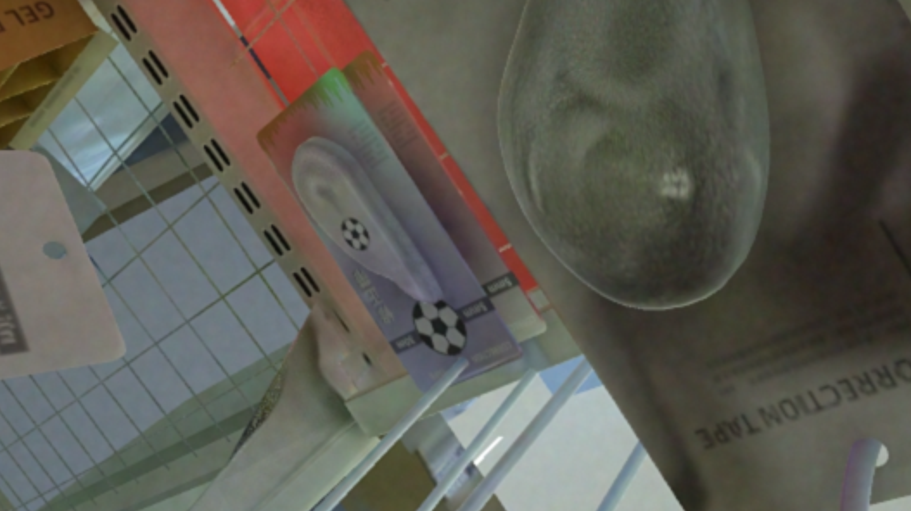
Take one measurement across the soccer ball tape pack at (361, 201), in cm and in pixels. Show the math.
Actual span ≈ 16.1 cm
Edges: (295, 100), (475, 376)
Span in the image = √((475 − 295)² + (376 − 100)²) = 330 px
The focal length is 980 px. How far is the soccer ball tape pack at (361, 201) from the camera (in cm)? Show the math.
Depth = focal length × actual span ÷ span in the image = 980 × 16.1 ÷ 330 = 47.8 cm
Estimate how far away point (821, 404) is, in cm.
19.8
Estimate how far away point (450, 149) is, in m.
0.214
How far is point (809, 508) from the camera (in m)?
0.208
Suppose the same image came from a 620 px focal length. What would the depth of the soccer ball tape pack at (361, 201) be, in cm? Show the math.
Depth = focal length × actual span ÷ span in the image = 620 × 16.1 ÷ 330 = 30.2 cm
